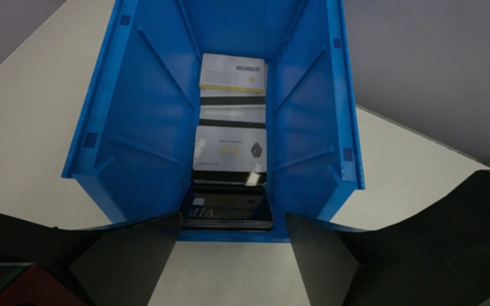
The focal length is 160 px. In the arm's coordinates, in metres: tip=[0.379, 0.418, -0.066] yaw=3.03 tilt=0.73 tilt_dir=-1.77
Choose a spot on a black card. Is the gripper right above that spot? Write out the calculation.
Black card: at (217, 195)
Going straight down, the gripper lands at: (232, 205)
Gap right in the picture ≈ -0.015 m
Gap up in the picture ≈ 0.009 m
Picture right, in the arm's axes = (cos(yaw), sin(yaw)) = (cos(3.03), sin(3.03)) = (-0.994, 0.111)
Picture up, in the arm's axes = (-sin(yaw), cos(yaw)) = (-0.111, -0.994)
Move = gap right × picture right + gap up × picture up = -0.015 × (-0.994, 0.111) + 0.009 × (-0.111, -0.994) = (0.014, -0.011) m
Goal = tip + move = (0.379, 0.418) + (0.014, -0.011) = (0.393, 0.407) m
Length of the move = √(0.014² + (-0.011)²) = 0.018 m
Lined up (within 0.02 m)? 0.018 < 0.02, so yes
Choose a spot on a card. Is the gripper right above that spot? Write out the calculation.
Card: at (244, 156)
Going straight down, the gripper lands at: (232, 205)
Gap right in the picture ≈ 0.013 m
Gap up in the picture ≈ 0.054 m
Picture right, in the arm's axes = (cos(yaw), sin(yaw)) = (cos(3.03), sin(3.03)) = (-0.994, 0.111)
Picture up, in the arm's axes = (-sin(yaw), cos(yaw)) = (-0.111, -0.994)
Move = gap right × picture right + gap up × picture up = 0.013 × (-0.994, 0.111) + 0.054 × (-0.111, -0.994) = (-0.019, -0.052) m
Goal = tip + move = (0.379, 0.418) + (-0.019, -0.052) = (0.360, 0.366) m
Length of the move = √((-0.019)² + (-0.052)²) = 0.055 m
Lined up (within 0.02 m)? 0.055 ≥ 0.02, so no
